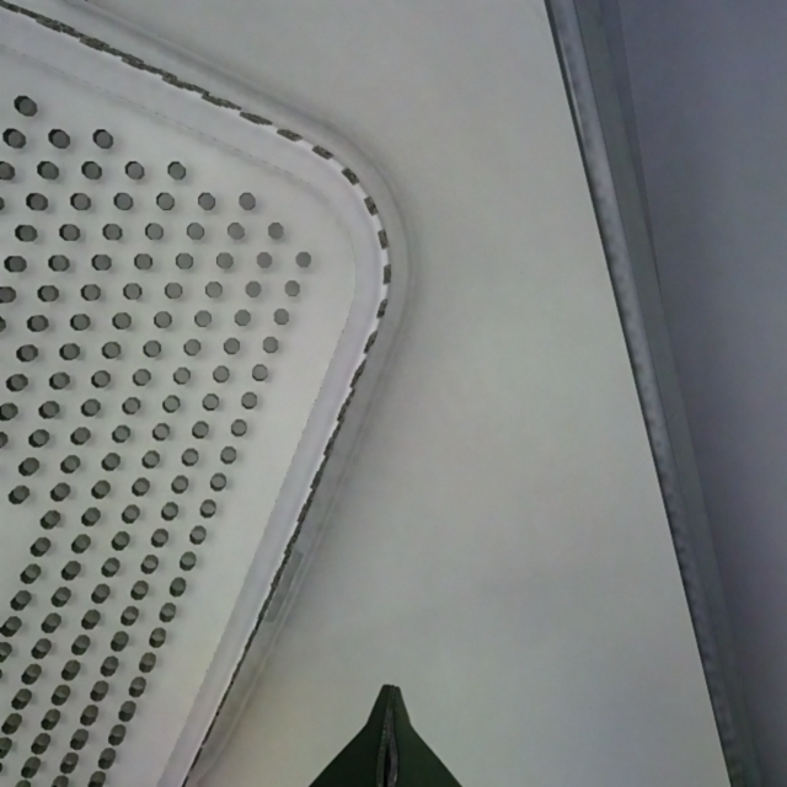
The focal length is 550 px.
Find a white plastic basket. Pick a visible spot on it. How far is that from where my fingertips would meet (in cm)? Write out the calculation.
Where the fingertips would meet: at (386, 744), depth ≈ 16.6 cm
White plastic basket: at (348, 240), depth ≈ 17.5 cm
Ahead = object depth − fingertip depth = 17.5 − 16.6 = 0.9 cm
Right of the fingertips ≈ -1.2 cm
Down from the fingertips ≈ -15.5 cm
Straight-line distance = √(ahead² + right² + down²) = √(0.9² + (-1.2)² + (-15.5)²) = 15.6 cm
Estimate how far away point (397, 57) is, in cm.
25.1
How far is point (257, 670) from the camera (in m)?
0.283
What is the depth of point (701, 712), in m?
0.340
